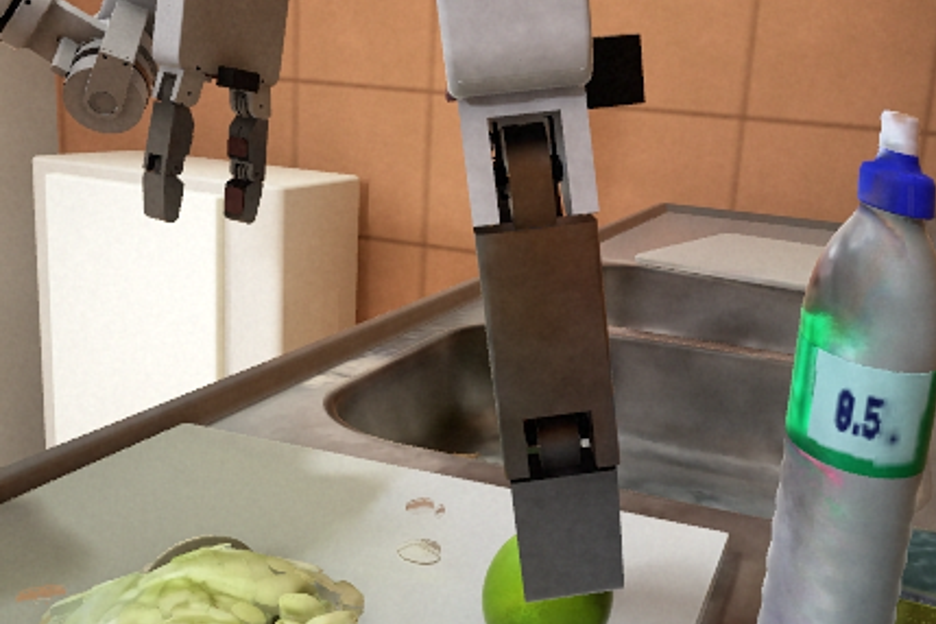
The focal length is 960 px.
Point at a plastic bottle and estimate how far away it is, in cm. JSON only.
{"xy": [860, 280], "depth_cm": 34.5}
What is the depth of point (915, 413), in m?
0.35
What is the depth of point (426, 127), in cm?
215.6
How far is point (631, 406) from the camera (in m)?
0.96
